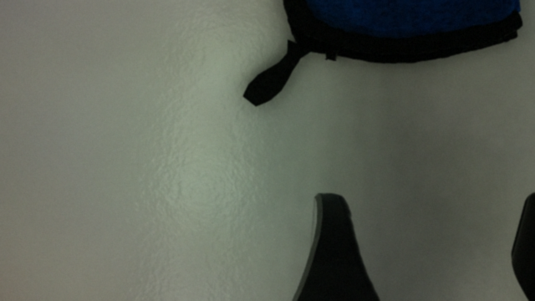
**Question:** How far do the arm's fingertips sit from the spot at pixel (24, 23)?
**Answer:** 0.208 m.

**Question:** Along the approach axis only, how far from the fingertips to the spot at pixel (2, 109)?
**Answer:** 0.136 m.

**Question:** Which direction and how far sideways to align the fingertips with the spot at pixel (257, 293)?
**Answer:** Left: 0.038 m.

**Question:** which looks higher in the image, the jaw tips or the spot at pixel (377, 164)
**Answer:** The spot at pixel (377, 164).

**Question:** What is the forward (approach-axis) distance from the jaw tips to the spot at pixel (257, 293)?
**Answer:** 0.104 m.

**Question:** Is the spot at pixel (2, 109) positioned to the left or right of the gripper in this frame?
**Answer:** Left.

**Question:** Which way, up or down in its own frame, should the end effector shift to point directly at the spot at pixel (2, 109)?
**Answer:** Down.

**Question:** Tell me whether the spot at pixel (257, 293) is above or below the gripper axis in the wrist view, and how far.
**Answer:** Down: 0.112 m.

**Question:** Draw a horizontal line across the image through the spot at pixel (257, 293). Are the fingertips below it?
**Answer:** No.

